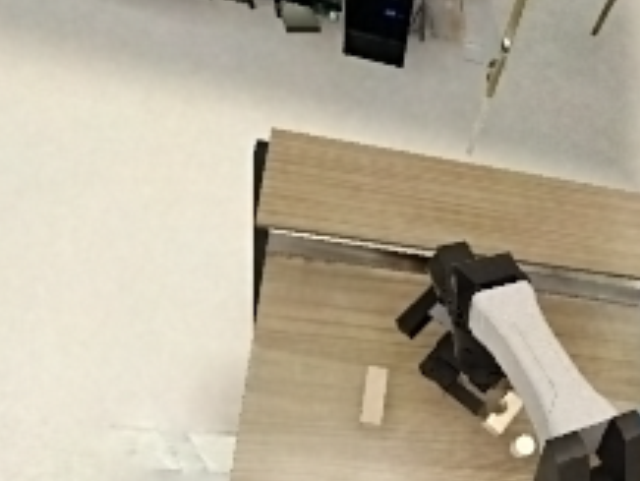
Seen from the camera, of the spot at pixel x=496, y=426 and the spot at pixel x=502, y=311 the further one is the spot at pixel x=496, y=426.
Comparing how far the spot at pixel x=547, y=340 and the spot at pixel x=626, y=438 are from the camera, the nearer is the spot at pixel x=626, y=438.
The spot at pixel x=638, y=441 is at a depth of 41.6 centimeters.
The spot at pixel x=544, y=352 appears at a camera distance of 49.6 centimeters.
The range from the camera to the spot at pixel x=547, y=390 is 46.5 centimeters.
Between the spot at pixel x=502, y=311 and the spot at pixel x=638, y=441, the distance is 17.8 centimeters.
